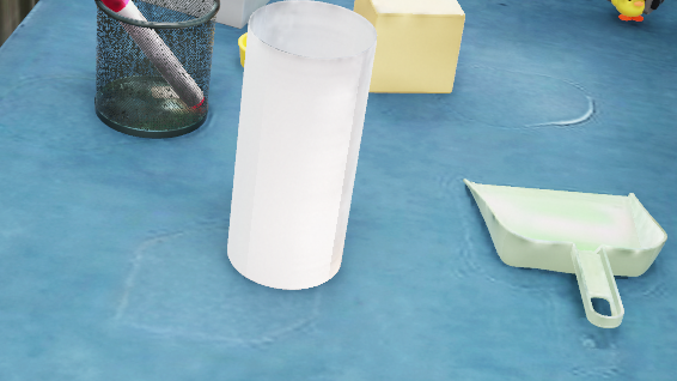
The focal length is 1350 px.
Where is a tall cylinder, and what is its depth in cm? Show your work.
Pixel: (278, 187)
Edges: (288, 288), (315, 1)
Span in pixels = √((315 − 288)² + (288 − 1)²) = 288 px
Physical span ≈ 17.8 cm
Distance from the camera = focal length × physical span ÷ span in pixels = 1350 × 17.8 ÷ 288 = 83.4 cm
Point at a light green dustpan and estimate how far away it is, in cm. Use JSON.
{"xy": [536, 223], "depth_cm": 94.2}
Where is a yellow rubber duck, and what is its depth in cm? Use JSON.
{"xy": [629, 10], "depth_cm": 122.7}
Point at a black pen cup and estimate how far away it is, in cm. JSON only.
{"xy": [140, 106], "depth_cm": 101.3}
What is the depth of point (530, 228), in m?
0.936
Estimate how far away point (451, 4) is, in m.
1.060
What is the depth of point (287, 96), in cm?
77.1
